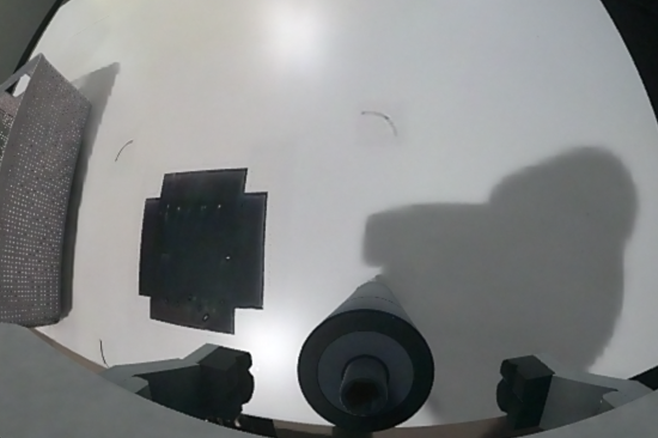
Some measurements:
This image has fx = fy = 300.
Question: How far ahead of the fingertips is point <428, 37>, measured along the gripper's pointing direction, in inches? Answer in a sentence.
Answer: I'd say 7.9in.

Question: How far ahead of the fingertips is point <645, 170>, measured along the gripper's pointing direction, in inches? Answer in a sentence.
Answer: I'd say 6.8in.

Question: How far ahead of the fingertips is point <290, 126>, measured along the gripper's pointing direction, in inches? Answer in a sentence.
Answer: I'd say 7.1in.

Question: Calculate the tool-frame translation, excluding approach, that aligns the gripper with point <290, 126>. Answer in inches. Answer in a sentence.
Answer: It's 3.2in left and 5.4in up.

